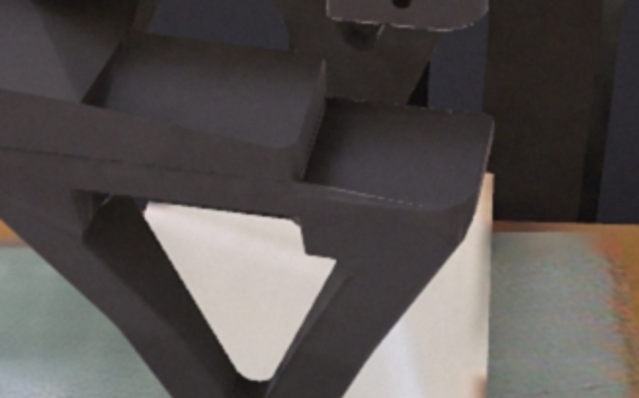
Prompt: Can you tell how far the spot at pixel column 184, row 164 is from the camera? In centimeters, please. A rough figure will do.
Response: 25

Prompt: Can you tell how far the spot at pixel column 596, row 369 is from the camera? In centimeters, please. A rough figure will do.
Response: 35

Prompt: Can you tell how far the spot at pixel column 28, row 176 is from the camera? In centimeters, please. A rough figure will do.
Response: 26

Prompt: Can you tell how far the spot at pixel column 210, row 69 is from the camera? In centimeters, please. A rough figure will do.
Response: 26

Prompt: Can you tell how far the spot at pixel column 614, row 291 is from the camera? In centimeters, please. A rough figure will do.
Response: 36

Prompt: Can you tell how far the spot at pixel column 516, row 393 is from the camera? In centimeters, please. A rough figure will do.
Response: 34

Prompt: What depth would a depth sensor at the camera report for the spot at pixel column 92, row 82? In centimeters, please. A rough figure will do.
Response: 25

